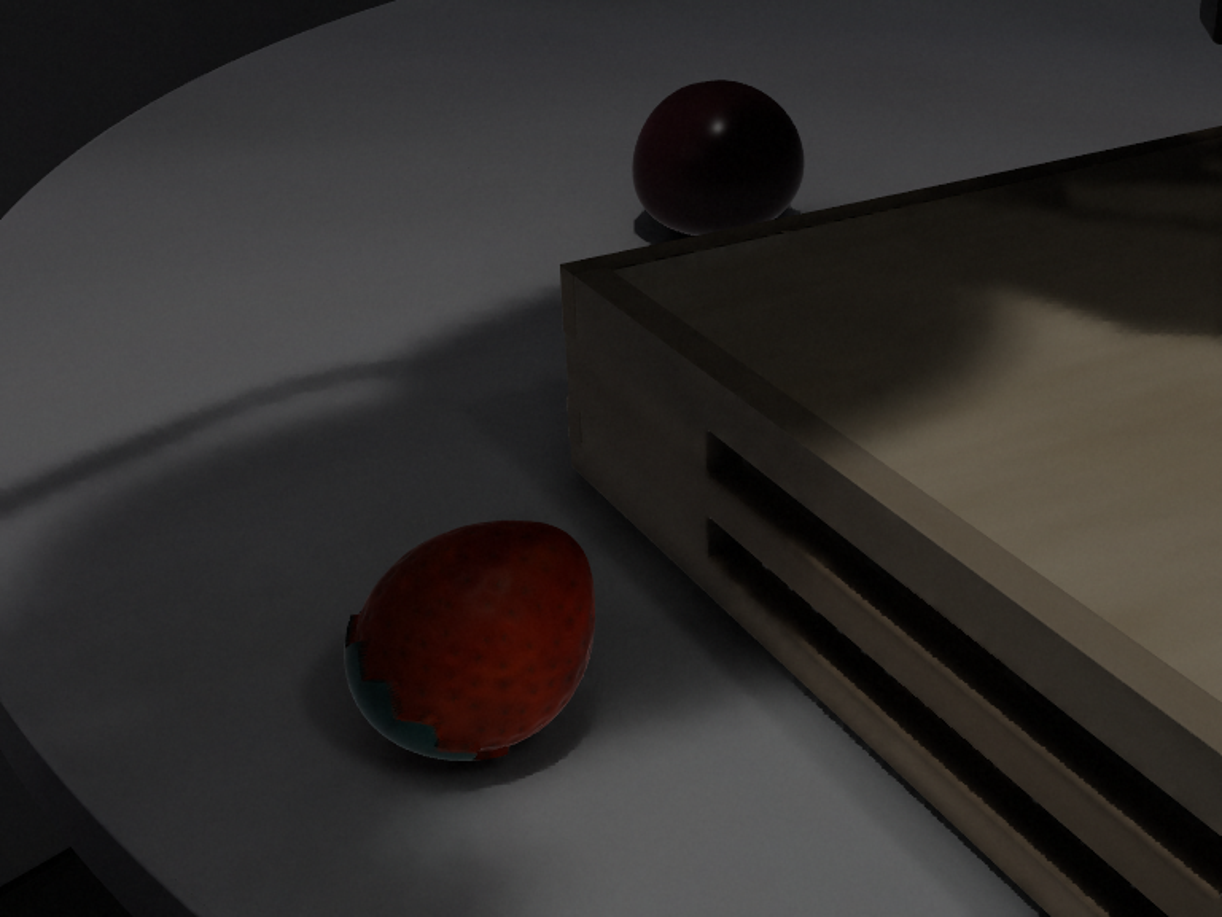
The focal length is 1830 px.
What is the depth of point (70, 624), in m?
0.394
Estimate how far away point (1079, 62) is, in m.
0.752
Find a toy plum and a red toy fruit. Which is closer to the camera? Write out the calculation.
Toy plum: at (696, 150), depth ≈ 55.9 cm
Red toy fruit: at (463, 605), depth ≈ 32.7 cm
Comparison: 32.7 < 55.9
Answer: red toy fruit
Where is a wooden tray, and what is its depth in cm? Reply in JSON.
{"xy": [1017, 499], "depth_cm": 31.8}
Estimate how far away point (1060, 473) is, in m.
0.326
